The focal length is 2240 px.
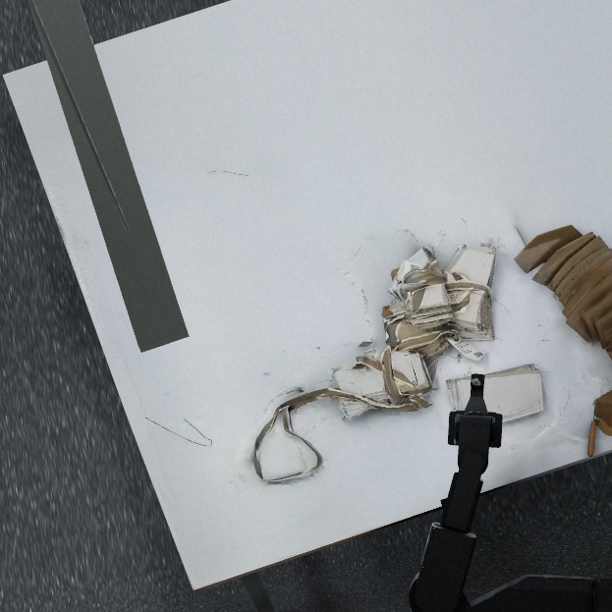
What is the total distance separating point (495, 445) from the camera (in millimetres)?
4272

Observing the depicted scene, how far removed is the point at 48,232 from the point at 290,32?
1.109 meters

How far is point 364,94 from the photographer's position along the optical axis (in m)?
4.752

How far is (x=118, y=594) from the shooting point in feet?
17.499

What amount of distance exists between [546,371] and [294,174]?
679 mm

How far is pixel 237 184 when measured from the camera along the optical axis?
470.8cm

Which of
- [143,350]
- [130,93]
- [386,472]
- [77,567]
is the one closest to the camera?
[143,350]

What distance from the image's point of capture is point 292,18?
482.1cm

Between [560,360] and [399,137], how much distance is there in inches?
23.27

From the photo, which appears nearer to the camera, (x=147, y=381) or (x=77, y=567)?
(x=147, y=381)

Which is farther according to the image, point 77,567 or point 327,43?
point 77,567

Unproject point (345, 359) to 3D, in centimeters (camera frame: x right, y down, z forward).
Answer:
(8.0, 10.8, 456.8)

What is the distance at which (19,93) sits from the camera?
481.1 centimetres

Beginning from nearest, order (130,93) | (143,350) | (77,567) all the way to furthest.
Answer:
(143,350) → (130,93) → (77,567)

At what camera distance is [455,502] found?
415.5 cm

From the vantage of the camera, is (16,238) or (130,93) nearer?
(130,93)

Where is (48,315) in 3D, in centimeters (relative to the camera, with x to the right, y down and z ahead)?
(-63.9, 2.4, 557.3)

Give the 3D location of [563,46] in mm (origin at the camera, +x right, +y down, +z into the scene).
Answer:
(544, -548, 4754)

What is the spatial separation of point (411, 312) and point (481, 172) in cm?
37.4

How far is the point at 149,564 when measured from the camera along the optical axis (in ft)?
17.559

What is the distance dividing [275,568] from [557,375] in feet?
3.614

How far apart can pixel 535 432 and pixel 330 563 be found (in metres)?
0.990

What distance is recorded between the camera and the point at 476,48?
476.7 centimetres
